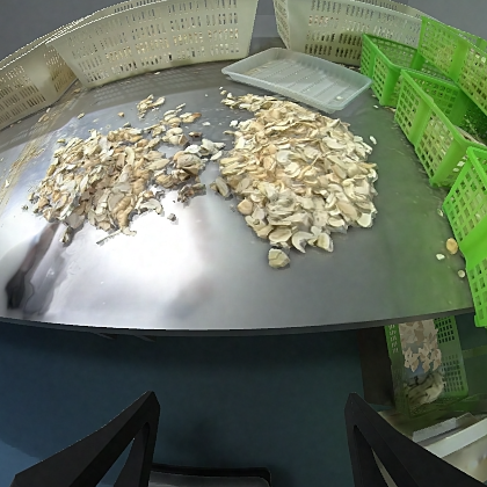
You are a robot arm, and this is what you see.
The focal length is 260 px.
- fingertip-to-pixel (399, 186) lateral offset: right 20.3cm
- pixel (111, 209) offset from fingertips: left 18.8cm, up 4.7cm, forward 23.0cm
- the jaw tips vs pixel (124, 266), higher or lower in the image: lower
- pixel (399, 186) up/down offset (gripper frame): up 7.2cm
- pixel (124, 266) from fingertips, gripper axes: left 15.2cm, down 1.0cm, forward 17.9cm
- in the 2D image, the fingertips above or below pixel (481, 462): above
